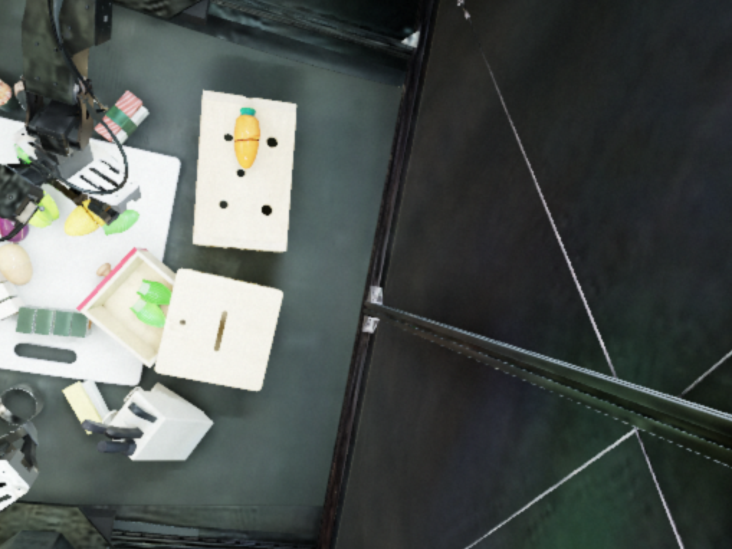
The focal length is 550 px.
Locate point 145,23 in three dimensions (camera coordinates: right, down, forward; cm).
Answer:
(-33.5, -38.1, 85.0)

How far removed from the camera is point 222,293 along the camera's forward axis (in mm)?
779

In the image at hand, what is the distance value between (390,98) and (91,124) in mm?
503

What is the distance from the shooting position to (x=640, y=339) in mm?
338

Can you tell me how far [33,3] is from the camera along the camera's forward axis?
500 millimetres

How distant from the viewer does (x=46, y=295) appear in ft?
2.687

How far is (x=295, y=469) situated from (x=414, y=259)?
0.423m

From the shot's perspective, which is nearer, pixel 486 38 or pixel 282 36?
pixel 486 38

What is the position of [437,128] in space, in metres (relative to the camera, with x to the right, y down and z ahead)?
(0.104, -0.211, 0.802)

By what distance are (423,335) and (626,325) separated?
296 mm

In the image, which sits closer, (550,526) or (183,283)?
(550,526)

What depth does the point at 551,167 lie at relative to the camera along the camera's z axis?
1.572ft

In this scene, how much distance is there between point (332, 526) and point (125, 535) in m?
0.331

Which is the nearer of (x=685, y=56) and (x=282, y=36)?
(x=685, y=56)

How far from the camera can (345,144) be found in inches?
36.53

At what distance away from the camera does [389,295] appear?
34.68 inches

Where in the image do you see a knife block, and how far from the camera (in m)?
(156,443), 0.755 m

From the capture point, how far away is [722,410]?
27.4 cm

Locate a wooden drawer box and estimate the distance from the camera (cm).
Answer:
(196,337), 77.2 cm
